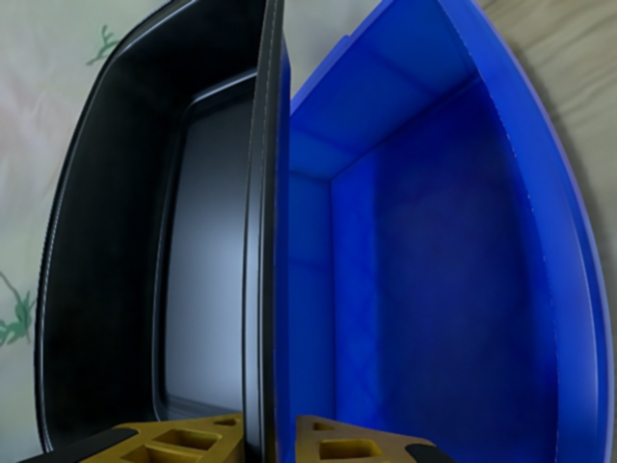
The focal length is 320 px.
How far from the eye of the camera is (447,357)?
17.3cm

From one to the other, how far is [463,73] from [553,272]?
7.15 inches

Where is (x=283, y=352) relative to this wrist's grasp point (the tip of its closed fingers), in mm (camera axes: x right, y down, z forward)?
(1, -15, 22)

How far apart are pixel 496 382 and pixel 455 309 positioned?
0.053 m

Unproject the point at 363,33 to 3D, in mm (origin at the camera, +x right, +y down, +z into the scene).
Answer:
(34, -122, 168)

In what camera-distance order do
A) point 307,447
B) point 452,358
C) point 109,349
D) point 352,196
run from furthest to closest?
1. point 352,196
2. point 452,358
3. point 109,349
4. point 307,447

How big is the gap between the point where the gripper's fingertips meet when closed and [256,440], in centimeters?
2.6

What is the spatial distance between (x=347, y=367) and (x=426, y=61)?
0.813 ft

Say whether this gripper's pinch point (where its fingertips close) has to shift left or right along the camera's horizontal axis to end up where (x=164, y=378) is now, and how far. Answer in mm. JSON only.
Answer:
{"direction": "left", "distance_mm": 60}

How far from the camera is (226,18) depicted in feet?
0.437

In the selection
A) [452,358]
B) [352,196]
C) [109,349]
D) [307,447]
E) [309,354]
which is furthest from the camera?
[352,196]

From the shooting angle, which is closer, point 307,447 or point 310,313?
point 307,447

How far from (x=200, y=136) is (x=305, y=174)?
175 millimetres

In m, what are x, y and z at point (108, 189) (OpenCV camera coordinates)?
(-0.103, -0.022, 0.140)

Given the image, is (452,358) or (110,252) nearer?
(110,252)

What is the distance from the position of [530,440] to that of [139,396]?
0.201m

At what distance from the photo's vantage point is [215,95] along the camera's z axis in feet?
0.563

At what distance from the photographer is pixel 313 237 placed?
1.006 ft

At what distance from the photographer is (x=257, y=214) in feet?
0.214

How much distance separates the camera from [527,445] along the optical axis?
0.360 feet

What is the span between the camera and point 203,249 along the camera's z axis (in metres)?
0.138

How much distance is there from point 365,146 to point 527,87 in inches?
8.18

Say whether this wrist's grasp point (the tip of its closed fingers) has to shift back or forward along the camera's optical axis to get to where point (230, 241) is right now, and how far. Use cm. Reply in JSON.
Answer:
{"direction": "forward", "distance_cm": 5.8}

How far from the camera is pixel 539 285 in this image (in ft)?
0.433

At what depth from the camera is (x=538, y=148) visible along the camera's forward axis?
0.070m

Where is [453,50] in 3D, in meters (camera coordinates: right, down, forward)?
(0.096, -0.119, 0.171)

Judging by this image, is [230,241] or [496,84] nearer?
[496,84]
